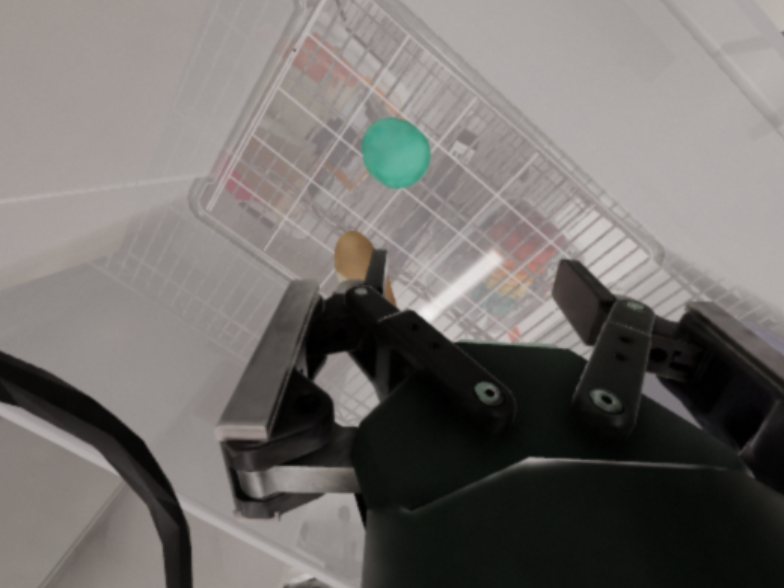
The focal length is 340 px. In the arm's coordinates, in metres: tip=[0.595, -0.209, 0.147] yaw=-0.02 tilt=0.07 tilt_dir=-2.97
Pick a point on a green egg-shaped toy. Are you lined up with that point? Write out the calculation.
Green egg-shaped toy: pixel (394, 150)
Where the gripper would land: (449, 171)
Gap right in the image ≈ -0.055 m
Gap up in the image ≈ 0.030 m
Image right, in the arm's axes = (cos(yaw), sin(yaw)) = (cos(-0.02), sin(-0.02)) = (1.000, -0.020)
Image up, in the arm's axes = (-sin(yaw), cos(yaw)) = (0.020, 1.000)
Move = gap right × image right + gap up × image up = -0.055 × (1.000, -0.020) + 0.030 × (0.020, 1.000) = (-0.054, 0.031) m
New position = tip + move = (0.595, -0.209) + (-0.054, 0.031) = (0.541, -0.178) m
Distance to move = √((-0.054)² + 0.031²) = 0.062 m
Lined up (within 0.02 m)? 0.062 ≥ 0.02, so no
